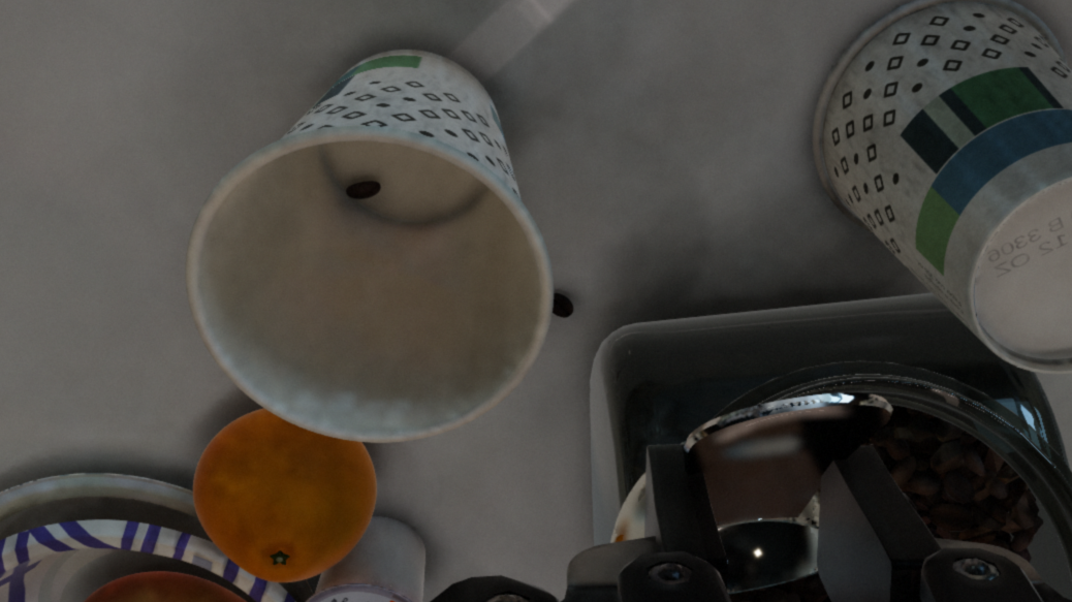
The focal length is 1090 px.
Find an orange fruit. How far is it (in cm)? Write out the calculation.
Location: (297, 477)
Edges: (195, 470), (366, 529)
Apparent size = √((366 − 195)² + (529 − 470)²) = 181 px
Physical size ≈ 6.4 cm
Distance from the camera = focal length × physical size ÷ apparent size = 1090 × 6.4 ÷ 181 = 38.5 cm
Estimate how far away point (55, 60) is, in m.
0.349
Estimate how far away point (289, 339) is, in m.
0.302
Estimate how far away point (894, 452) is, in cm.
33.5
